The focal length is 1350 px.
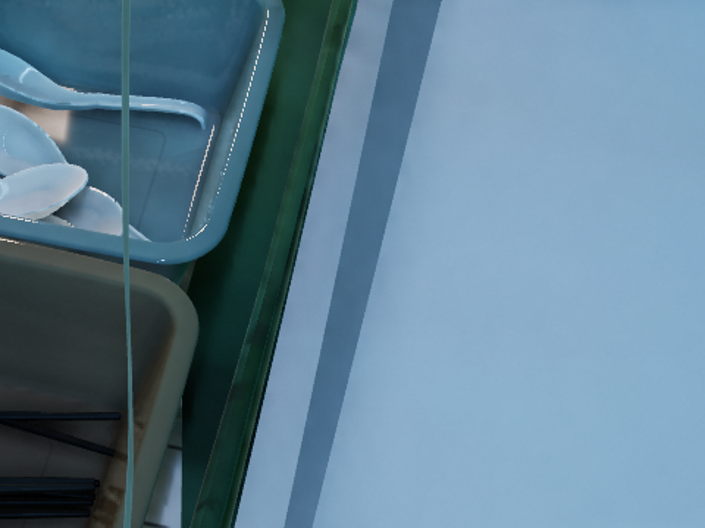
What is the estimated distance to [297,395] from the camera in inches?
30.61

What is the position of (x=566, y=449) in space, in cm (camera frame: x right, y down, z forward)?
(12.3, 10.7, 78.0)

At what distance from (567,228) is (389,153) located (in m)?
0.51

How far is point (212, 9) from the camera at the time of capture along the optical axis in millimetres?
846

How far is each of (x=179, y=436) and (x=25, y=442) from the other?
8.4 centimetres

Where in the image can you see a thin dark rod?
(11, 500)

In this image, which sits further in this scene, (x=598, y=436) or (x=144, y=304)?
(x=598, y=436)

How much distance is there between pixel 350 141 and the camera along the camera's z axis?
35.39 inches

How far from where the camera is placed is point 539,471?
30.27 inches

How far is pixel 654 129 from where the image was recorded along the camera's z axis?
3.089 ft

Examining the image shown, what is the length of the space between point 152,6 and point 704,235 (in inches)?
15.21

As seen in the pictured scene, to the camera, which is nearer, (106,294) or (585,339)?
(106,294)

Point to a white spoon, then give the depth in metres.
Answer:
(2, 128), 0.840 metres

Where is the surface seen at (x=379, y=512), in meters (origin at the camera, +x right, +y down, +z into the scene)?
(0.015, 0.136, 0.740)

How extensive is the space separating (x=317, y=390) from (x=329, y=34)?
487mm

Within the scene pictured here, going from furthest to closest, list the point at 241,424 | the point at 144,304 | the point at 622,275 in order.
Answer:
1. the point at 622,275
2. the point at 241,424
3. the point at 144,304

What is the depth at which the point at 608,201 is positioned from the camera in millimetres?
897

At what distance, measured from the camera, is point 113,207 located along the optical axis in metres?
0.80

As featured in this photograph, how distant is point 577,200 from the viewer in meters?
0.89
